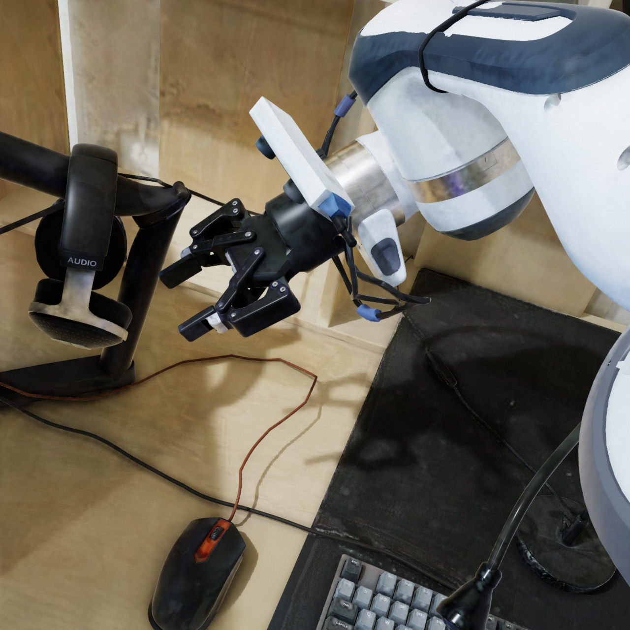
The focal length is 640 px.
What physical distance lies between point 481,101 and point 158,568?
1.795ft

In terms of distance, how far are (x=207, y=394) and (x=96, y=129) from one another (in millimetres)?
661

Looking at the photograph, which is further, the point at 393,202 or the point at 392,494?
the point at 392,494

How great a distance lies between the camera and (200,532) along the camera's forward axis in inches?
25.61

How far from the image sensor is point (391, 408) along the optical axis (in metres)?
0.874

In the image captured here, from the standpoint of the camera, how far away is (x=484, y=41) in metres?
0.333

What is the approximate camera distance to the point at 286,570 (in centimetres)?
67.6

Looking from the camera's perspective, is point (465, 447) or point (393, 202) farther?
point (465, 447)

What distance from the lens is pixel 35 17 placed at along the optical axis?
3.340ft

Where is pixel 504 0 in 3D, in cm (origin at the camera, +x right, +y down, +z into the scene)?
(11.0, -18.2, 37.0)

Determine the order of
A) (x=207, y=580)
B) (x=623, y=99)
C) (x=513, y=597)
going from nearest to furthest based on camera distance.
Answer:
(x=623, y=99) → (x=207, y=580) → (x=513, y=597)

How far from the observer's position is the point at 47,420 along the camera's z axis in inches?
30.33

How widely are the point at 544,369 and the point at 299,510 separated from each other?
17.88 inches

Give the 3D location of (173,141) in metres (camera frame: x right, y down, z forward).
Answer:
(-0.251, -0.308, 1.133)

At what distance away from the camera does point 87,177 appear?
0.602 metres

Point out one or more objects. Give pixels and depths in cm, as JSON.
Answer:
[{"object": "black inline cable module", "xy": [440, 371], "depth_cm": 90.8}, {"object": "black mouse", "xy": [199, 579], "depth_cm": 60.9}, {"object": "black keyboard cable", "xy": [29, 414], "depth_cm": 74.9}, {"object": "black lamp", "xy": [555, 532], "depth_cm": 73.7}, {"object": "reddish-brown mouse cable", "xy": [264, 434], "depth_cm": 75.3}]

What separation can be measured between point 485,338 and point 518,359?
5.9cm

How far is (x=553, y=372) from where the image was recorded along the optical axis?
3.157ft
